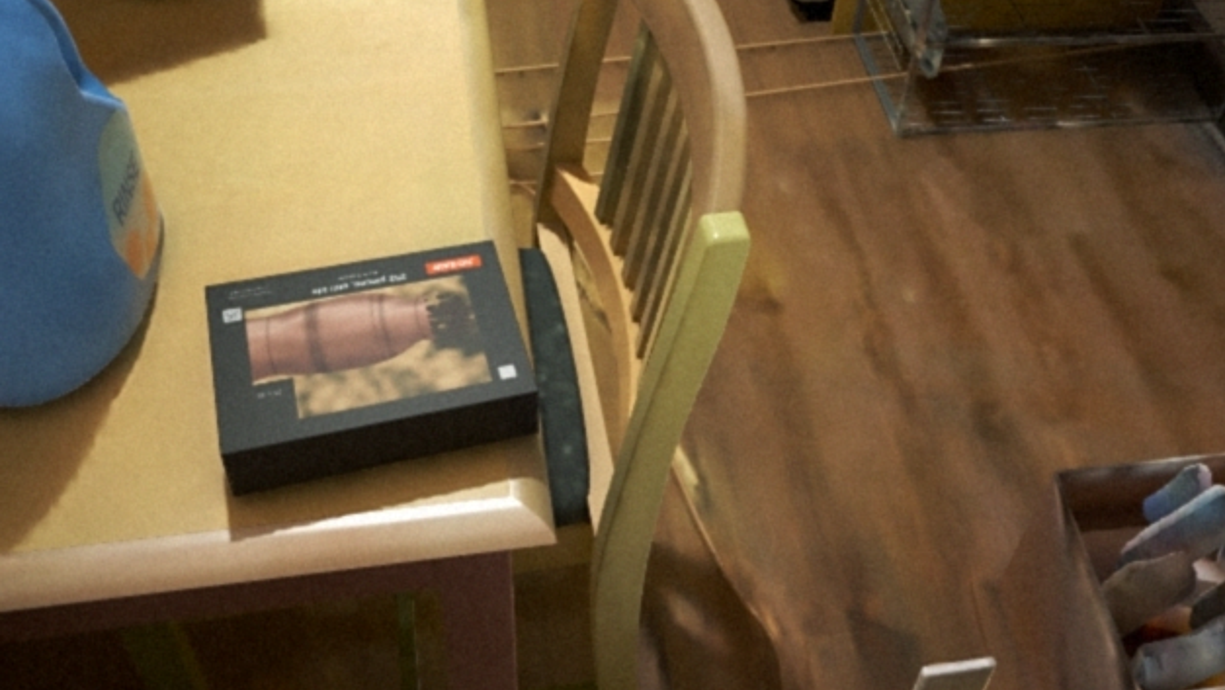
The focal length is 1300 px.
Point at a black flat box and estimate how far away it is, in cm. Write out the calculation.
Position in the image: (354, 376)
Opposite edges: (215, 392), (521, 331)
Apparent size = sqrt((521 - 215)**2 + (392 - 331)**2) = 312 px
Physical size ~ 19.4 cm
Depth = focal length * physical size / apparent size = 1300 * 19.4 / 312 = 80.8 cm
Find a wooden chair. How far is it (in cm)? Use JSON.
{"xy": [680, 214], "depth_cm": 108.1}
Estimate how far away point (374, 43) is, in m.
1.146
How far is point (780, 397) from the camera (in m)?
1.920
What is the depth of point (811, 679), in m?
1.620
